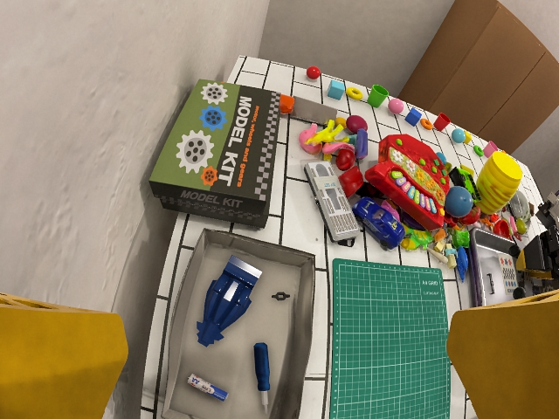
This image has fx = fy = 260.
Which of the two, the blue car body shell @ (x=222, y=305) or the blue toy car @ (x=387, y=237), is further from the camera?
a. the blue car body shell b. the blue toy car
b
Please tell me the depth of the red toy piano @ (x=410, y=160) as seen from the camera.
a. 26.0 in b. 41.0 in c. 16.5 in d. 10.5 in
c
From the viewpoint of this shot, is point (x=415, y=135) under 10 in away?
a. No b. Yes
a
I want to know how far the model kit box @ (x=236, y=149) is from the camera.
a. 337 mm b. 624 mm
a
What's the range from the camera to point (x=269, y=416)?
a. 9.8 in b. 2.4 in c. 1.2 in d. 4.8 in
a
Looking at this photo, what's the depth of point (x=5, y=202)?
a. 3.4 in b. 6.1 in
a
